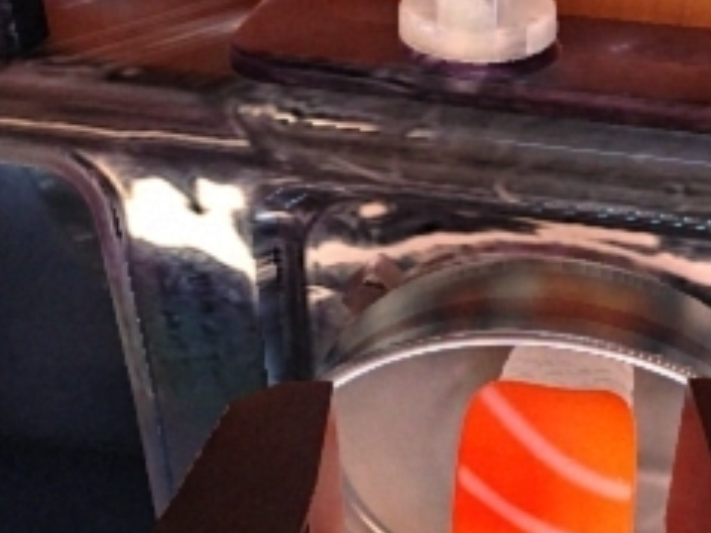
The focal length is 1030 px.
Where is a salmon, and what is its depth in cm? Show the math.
Pixel: (539, 442)
Edge pixels: (455, 491), (633, 502)
Span in pixels = sqrt((633 - 455)^2 + (502 - 491)^2) = 178 px
Actual span ≈ 2.7 cm
Distance from the camera = focal length * actual span / span in pixels = 1030 * 2.7 / 178 = 15.6 cm
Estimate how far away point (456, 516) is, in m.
0.16
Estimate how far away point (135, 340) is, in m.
0.20
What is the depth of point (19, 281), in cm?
23.8
